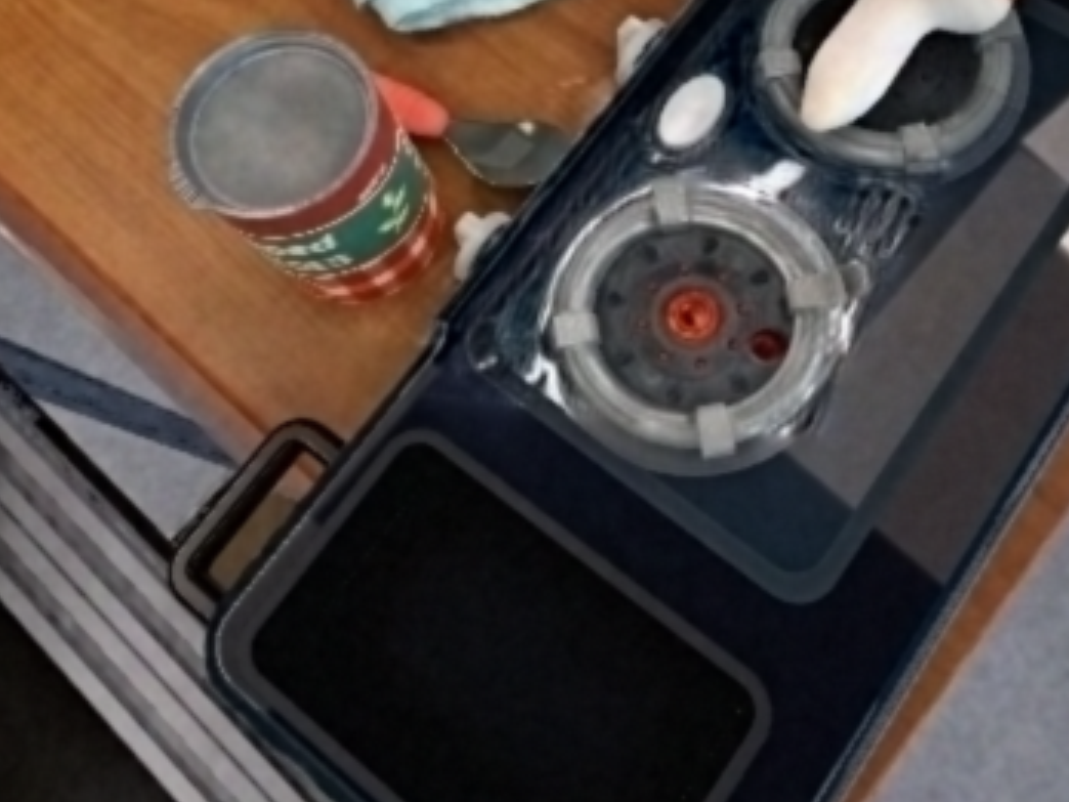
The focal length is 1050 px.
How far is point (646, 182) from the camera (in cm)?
33.8
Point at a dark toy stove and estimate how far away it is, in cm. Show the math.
Pixel: (450, 649)
Opposite edges: (548, 172), (1041, 471)
Apparent span = sqrt((1041 - 548)^2 + (471 - 172)^2) = 577 px
Actual span: about 17.3 cm
Depth = focal length * actual span / apparent span = 1050 * 17.3 / 577 = 31.5 cm
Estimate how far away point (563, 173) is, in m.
0.34
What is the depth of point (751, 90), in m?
0.35
